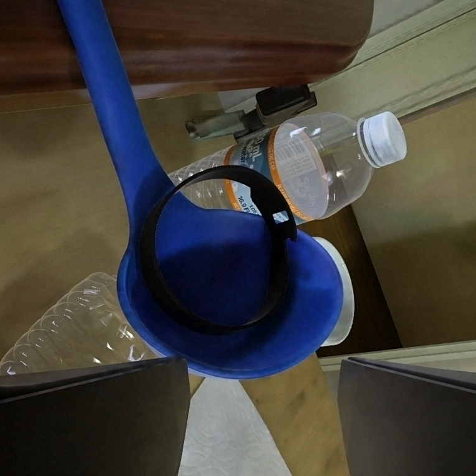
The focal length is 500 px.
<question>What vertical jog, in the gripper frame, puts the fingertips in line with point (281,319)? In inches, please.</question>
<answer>It's 2.0 inches down.</answer>
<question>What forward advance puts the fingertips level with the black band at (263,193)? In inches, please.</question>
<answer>4.2 inches or so.</answer>
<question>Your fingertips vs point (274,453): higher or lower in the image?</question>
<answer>In the image, the fingertips appear higher than point (274,453).</answer>
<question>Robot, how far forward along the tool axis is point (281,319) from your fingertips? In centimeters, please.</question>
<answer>Looks like 7.7 centimeters.</answer>
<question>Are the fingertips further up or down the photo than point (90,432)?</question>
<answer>In the photo, the fingertips appear further up.</answer>
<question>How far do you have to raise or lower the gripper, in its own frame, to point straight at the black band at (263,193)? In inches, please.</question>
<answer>Go 0.4 inches down.</answer>
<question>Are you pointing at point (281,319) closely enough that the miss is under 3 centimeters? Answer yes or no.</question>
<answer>no</answer>
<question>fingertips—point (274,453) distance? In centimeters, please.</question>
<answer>Looks like 37.3 centimeters.</answer>
